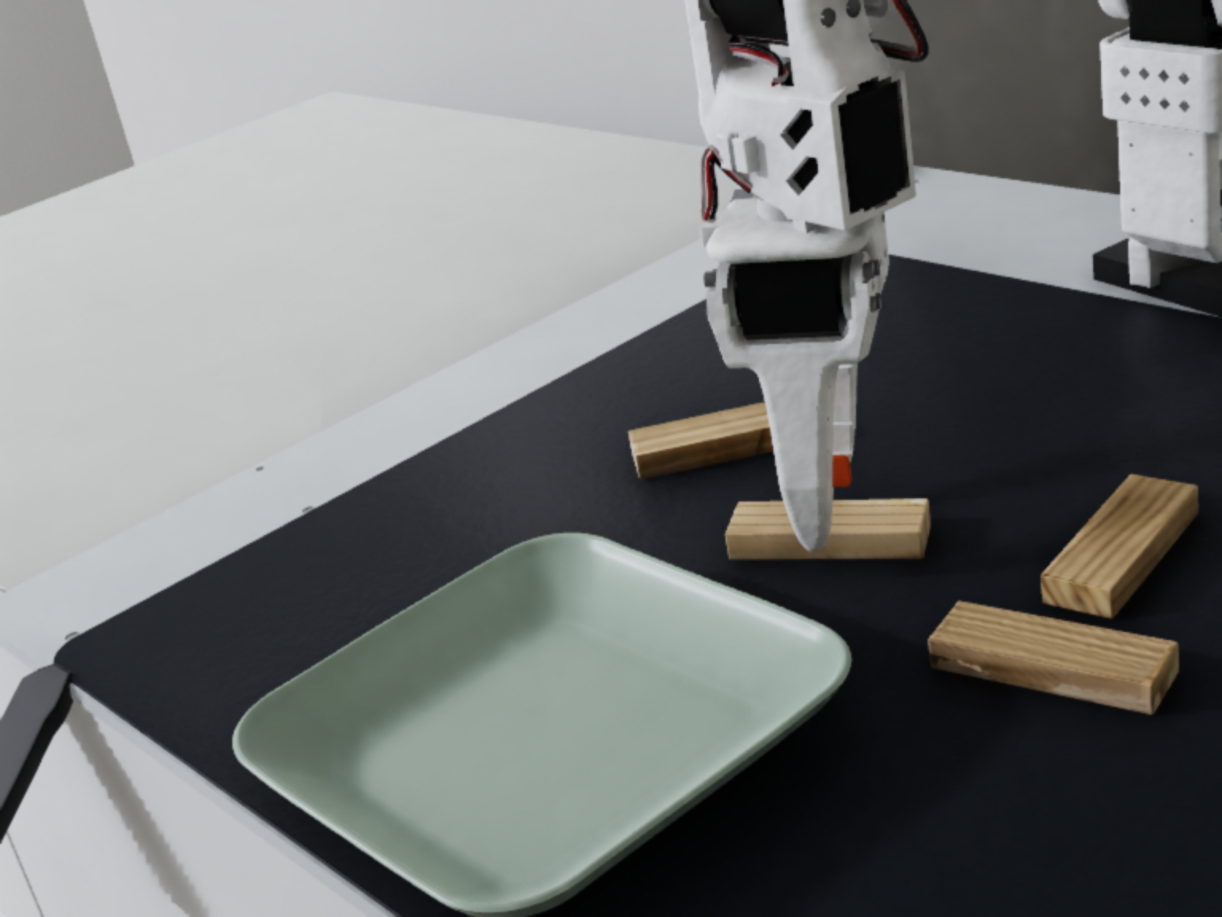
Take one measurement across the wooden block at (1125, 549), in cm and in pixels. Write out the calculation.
True size ~ 2.5 cm
Endpoints: (1090, 519), (1151, 570)
Size in pixels = sqrt((1151 - 1090)**2 + (570 - 519)**2) = 80 px
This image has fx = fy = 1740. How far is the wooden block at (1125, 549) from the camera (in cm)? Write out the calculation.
Depth = focal length * true size / size in pixels = 1740 * 2.5 / 80 = 54.4 cm
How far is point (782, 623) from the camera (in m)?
0.495
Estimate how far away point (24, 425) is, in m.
0.802
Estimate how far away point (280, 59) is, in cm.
132.3
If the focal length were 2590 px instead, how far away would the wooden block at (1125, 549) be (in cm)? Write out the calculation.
Depth = focal length * true size / size in pixels = 2590 * 2.5 / 80 = 80.9 cm
